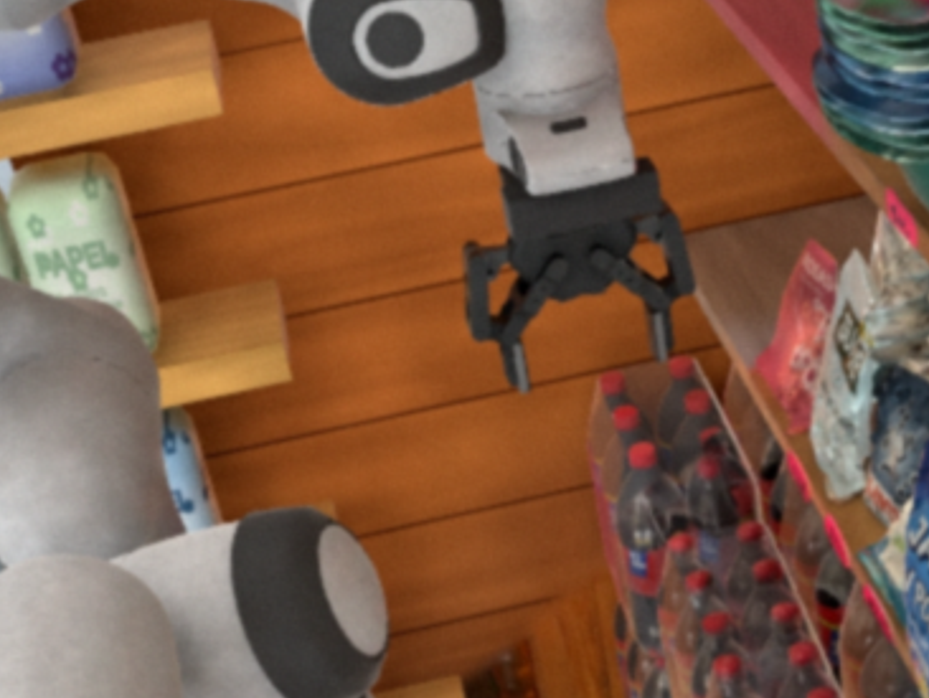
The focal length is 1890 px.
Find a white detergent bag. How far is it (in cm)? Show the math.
Pixel: (833, 447)
Edges: (836, 494), (852, 249)
Size in pixels = sqrt((852 - 836)**2 + (494 - 249)**2) = 246 px
Physical size ~ 21.2 cm
Depth = focal length * physical size / size in pixels = 1890 * 21.2 / 246 = 162.9 cm
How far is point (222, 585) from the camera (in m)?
0.885
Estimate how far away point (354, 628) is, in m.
0.895
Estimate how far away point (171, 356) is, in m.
1.935
